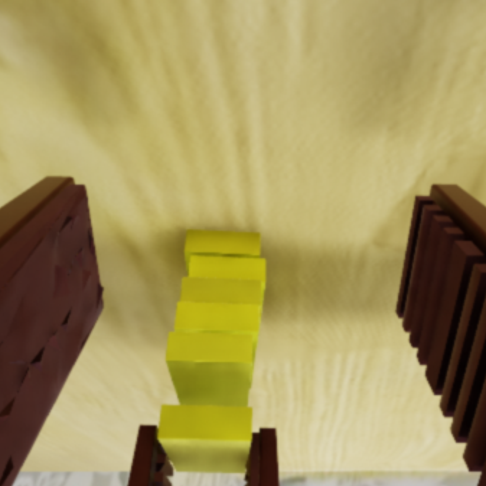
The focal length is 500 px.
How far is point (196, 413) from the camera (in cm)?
10.9
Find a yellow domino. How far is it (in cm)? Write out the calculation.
Location: (217, 381)
Edge pixels: (168, 368), (250, 370)
Size in the image = √((250 - 168)² + (370 - 368)²) = 82 px
True size ≈ 2.0 cm
Distance from the camera = focal length · true size / size in the image = 500 · 2.0 / 82 = 12.2 cm
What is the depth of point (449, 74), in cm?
9.2
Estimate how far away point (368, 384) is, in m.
0.249
